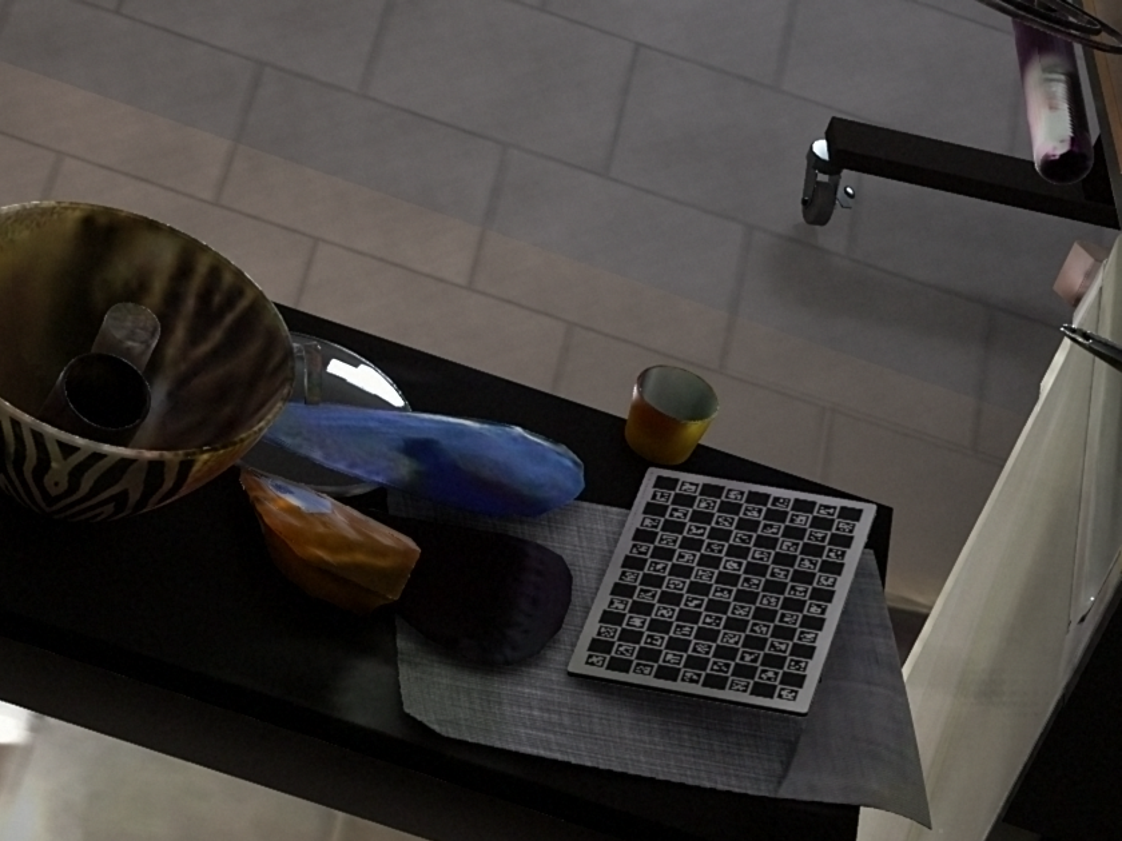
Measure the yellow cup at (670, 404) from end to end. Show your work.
Physical size ~ 8.7 cm
Edge pixels: (638, 453), (692, 372)
Size in pixels = sqrt((692 - 638)**2 + (453 - 372)**2) = 97 px
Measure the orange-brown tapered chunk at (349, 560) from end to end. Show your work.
Physical size ~ 13.7 cm
Edge pixels: (256, 514), (403, 587)
Size in pixels = sqrt((403 - 256)**2 + (587 - 514)**2) = 164 px
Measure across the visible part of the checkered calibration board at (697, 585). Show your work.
Physical size ~ 20.1 cm
Edge pixels: (606, 570), (842, 611)
Size in pixels = sqrt((842 - 606)**2 + (611 - 570)**2) = 240 px
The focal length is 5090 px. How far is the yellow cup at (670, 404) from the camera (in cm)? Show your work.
Distance = focal length * physical size / size in pixels = 5090 * 8.7 / 97 = 456.5 cm
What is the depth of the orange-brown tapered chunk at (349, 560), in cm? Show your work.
Distance = focal length * physical size / size in pixels = 5090 * 13.7 / 164 = 425.2 cm
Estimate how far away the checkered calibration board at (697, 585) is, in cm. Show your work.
Distance = focal length * physical size / size in pixels = 5090 * 20.1 / 240 = 426.3 cm
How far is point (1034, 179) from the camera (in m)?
6.067
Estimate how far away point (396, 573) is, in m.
4.124
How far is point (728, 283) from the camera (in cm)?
594.2
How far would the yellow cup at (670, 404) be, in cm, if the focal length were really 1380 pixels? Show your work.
Distance = focal length * physical size / size in pixels = 1380 * 8.7 / 97 = 123.8 cm
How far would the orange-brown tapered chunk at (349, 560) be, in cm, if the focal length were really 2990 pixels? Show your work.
Distance = focal length * physical size / size in pixels = 2990 * 13.7 / 164 = 249.8 cm
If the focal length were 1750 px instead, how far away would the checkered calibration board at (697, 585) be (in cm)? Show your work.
Distance = focal length * physical size / size in pixels = 1750 * 20.1 / 240 = 146.6 cm
